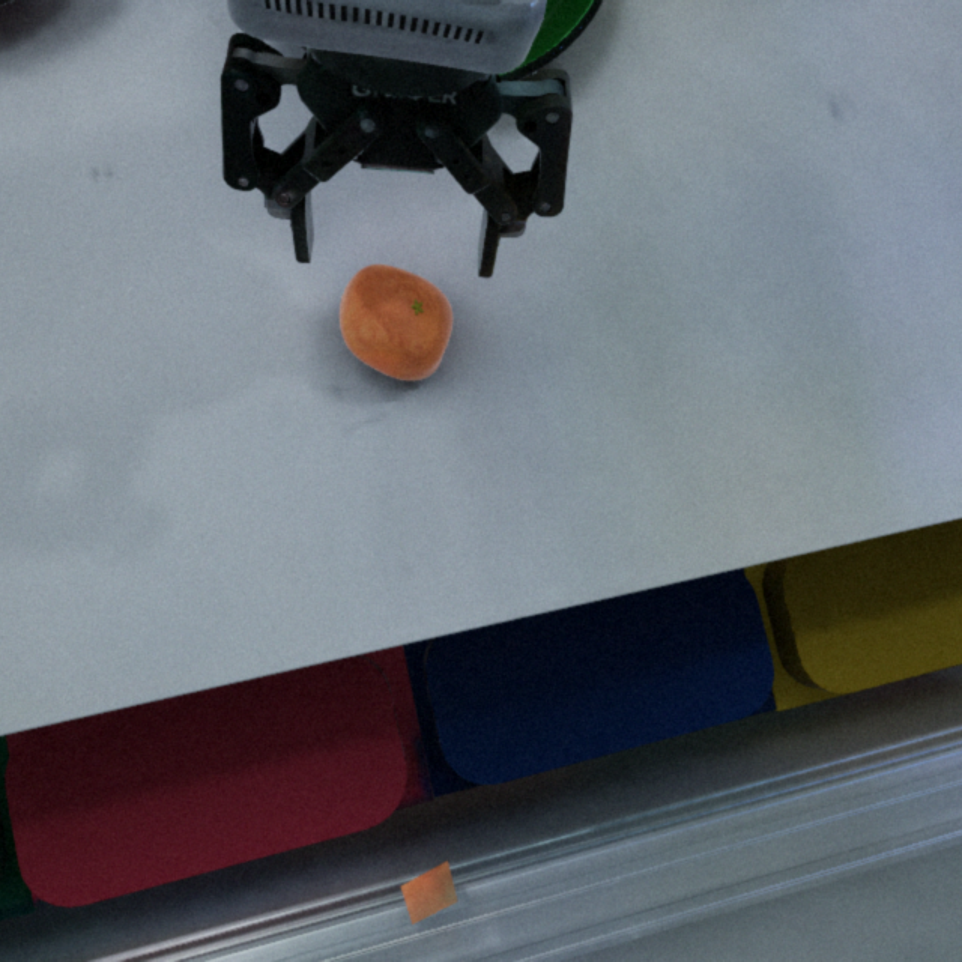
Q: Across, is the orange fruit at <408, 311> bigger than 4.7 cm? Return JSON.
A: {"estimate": true}
